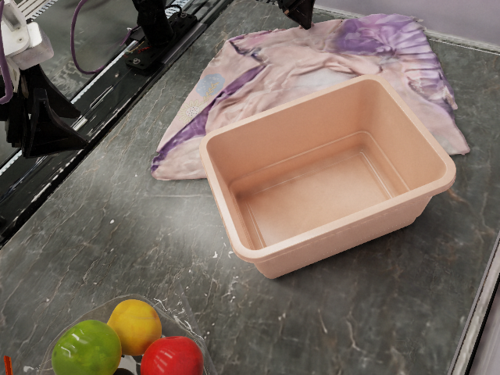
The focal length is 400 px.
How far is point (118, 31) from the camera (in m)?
1.017
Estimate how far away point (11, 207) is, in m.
0.767
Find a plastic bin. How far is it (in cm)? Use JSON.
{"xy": [305, 203], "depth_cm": 67.0}
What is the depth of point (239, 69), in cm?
86.7
